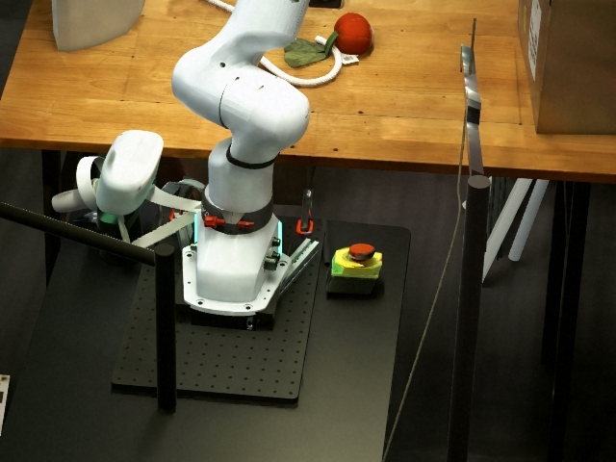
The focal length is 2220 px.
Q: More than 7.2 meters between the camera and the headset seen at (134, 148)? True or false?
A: false
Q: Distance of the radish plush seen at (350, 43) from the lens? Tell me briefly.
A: The depth is 4.28 meters.
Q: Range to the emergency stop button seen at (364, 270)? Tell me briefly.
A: About 3.75 meters from the camera.
